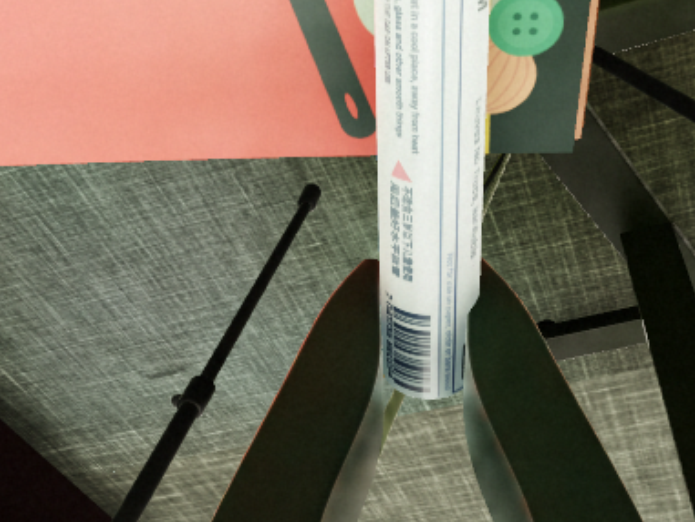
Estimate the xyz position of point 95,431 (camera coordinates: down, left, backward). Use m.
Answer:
(0.313, 0.464, -1.616)

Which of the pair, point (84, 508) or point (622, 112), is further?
point (84, 508)

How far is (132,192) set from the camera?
118.7 cm

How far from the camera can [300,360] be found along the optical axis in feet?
0.419

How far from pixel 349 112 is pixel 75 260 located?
1212 mm

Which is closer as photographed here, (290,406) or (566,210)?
(290,406)

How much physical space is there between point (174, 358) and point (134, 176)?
15.68 inches

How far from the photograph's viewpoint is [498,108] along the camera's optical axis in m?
0.146

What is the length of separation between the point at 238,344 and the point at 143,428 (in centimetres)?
32.0

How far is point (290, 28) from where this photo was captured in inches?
5.44

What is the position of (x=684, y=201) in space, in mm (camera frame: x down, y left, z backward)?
(-83, -475, -1132)

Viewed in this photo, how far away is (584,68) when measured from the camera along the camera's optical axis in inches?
5.66

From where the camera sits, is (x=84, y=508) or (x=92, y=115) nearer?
(x=92, y=115)

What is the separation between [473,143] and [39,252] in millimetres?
1261

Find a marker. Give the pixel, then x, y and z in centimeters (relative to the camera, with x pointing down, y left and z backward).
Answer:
(427, 99), at (-2.2, -1.1, -11.0)

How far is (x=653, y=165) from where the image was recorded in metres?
1.091

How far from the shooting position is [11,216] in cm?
123.4

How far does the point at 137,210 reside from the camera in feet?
3.973
